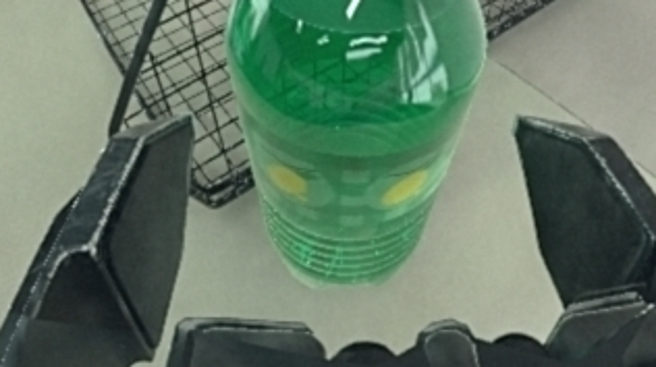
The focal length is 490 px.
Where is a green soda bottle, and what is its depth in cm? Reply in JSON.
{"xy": [329, 25], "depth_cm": 8.1}
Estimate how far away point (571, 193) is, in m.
0.079
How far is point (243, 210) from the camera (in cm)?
20.0
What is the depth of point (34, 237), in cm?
19.1
